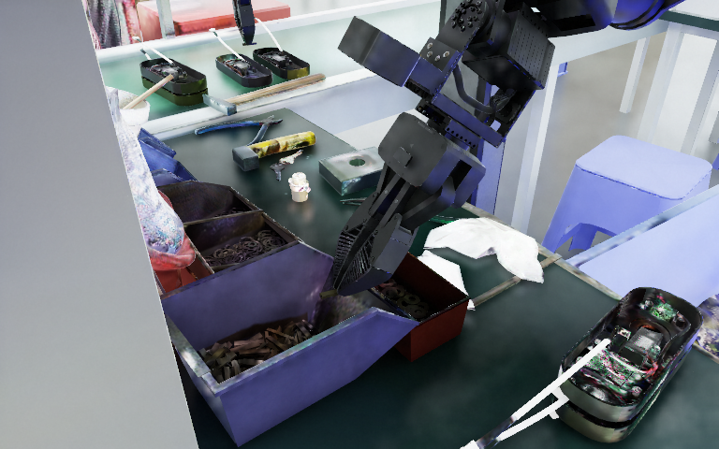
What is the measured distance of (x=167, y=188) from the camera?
0.745m

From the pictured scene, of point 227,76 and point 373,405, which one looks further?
point 227,76

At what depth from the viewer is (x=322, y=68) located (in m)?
1.347

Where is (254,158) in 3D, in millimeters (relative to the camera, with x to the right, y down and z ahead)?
(-164, -102, 916)

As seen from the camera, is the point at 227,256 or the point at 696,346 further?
the point at 227,256

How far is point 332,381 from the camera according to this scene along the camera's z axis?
538mm

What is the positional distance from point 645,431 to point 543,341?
126 millimetres

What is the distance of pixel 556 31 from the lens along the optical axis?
0.500 meters

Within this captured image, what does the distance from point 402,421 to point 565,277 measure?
0.296 m

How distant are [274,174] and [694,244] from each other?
702 millimetres

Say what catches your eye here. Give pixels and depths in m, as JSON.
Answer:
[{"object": "crumpled white tissue", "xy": [493, 240], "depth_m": 0.743}, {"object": "black device casing", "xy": [623, 352], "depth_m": 0.541}, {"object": "red box", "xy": [438, 296], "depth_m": 0.629}]

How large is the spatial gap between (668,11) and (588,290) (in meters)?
1.550

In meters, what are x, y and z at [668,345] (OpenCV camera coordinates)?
(0.285, 0.112, 0.543)

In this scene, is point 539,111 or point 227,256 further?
point 539,111

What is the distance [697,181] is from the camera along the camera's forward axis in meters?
1.500

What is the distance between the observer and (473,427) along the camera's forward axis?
0.521m

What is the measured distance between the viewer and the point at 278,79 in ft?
4.201

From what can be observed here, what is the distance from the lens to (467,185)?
0.503 meters
